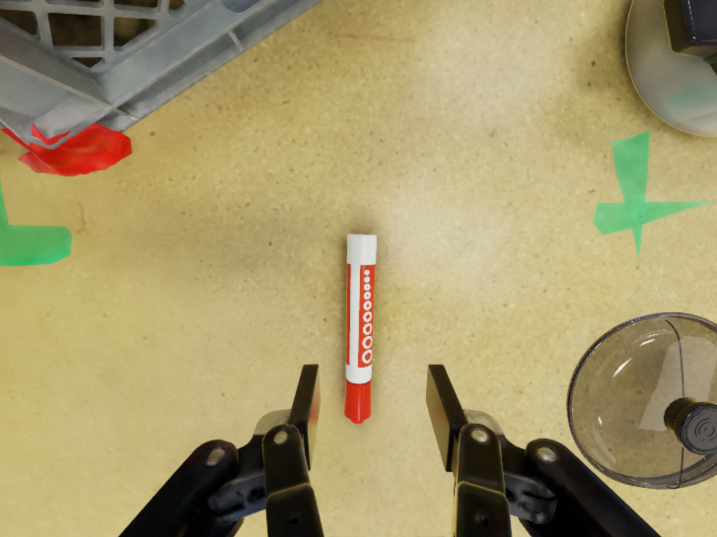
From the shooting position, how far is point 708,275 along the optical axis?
0.20 meters

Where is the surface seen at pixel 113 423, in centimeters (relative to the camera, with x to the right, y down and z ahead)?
(-16.8, 10.5, 21.6)

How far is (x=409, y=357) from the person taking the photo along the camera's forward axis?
0.690 feet

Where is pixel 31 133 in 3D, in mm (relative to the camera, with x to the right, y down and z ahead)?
(-180, -75, 168)

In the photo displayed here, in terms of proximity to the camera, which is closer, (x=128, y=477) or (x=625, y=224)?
(x=625, y=224)

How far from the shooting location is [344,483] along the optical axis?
0.732 feet

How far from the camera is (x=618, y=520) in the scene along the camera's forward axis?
0.08 meters

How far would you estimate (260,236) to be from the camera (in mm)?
199

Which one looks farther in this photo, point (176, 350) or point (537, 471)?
point (176, 350)

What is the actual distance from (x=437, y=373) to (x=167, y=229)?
0.18 meters

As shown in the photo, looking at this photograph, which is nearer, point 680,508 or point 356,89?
point 356,89

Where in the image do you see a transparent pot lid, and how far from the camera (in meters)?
(660, 366), 0.192 meters

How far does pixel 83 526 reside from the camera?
22.8 cm

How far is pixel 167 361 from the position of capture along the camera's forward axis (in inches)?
8.28

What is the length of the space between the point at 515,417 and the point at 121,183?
30.0 cm

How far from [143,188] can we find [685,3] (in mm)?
289

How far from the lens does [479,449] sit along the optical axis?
0.316ft

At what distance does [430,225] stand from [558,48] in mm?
129
